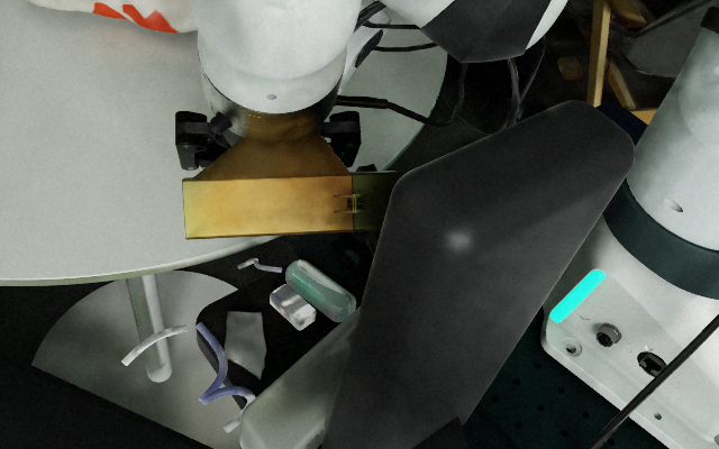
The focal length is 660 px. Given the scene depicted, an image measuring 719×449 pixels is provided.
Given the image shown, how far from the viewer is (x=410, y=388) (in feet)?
1.043

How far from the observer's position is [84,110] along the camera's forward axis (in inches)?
27.20

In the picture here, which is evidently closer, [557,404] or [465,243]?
[465,243]

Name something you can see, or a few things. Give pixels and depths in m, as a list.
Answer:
- small white block [296,317]: 0.523 m
- small case [333,300]: 0.534 m
- dark gray slab [458,291]: 0.256 m

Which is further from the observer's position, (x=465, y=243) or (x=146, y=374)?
(x=146, y=374)

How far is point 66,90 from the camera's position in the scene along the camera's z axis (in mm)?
707

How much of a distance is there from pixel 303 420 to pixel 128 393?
1.313 meters

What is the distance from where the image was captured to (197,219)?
406 mm

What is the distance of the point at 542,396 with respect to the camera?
51.2 cm

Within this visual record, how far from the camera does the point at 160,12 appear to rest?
0.775 metres

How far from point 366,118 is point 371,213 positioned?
1.124ft

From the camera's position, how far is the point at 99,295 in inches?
69.33

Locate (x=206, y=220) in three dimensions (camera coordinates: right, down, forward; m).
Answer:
(-0.095, -0.002, 0.407)

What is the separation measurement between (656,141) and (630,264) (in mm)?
92

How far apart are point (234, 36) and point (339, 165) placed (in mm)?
131

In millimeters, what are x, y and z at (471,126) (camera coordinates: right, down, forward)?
(411, -361, 2422)

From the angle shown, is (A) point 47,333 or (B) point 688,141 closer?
(B) point 688,141

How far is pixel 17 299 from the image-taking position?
1.733 m
